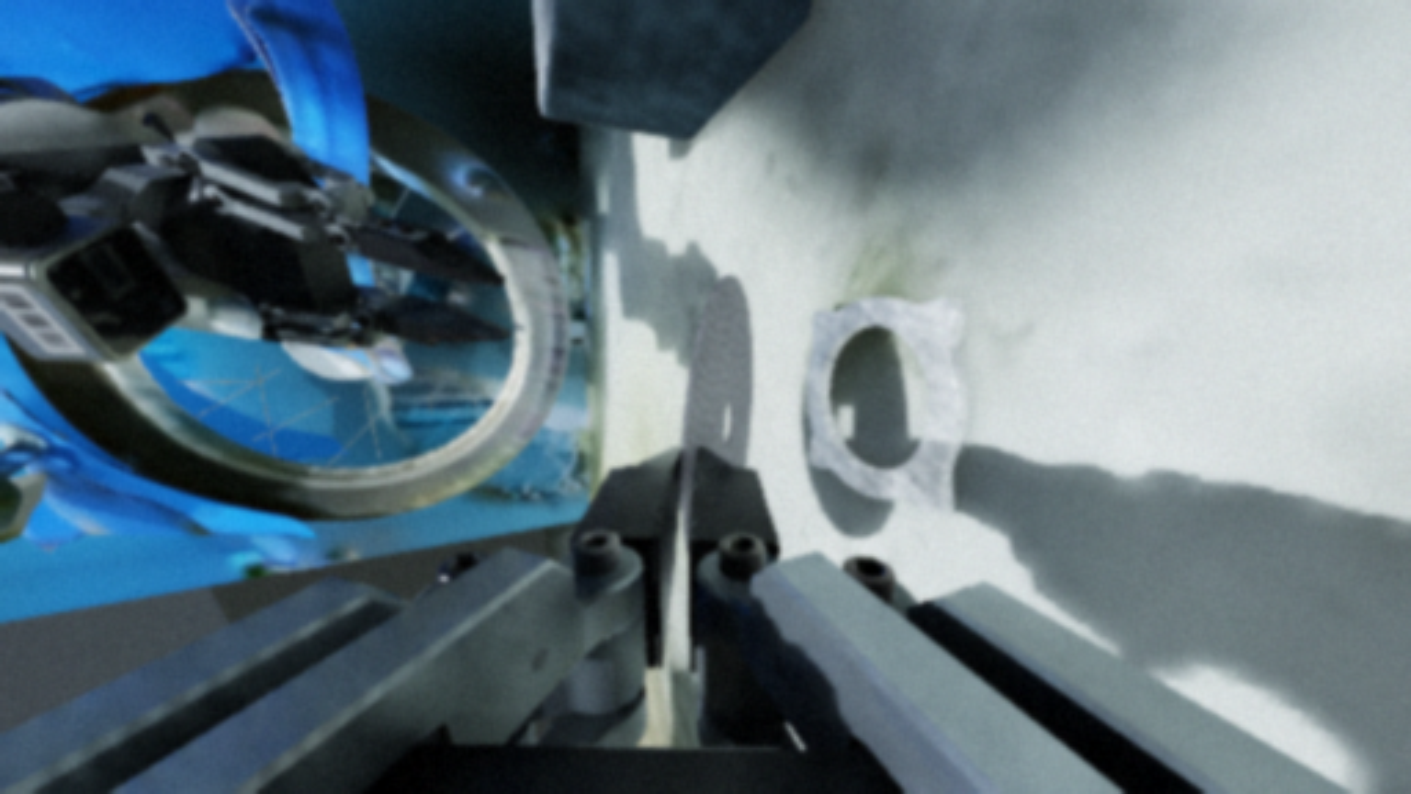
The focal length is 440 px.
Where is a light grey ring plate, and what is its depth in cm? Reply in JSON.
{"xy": [941, 445], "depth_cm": 15.0}
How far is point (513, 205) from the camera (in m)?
0.587
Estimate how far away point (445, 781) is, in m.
0.026
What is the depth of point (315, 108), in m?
0.418
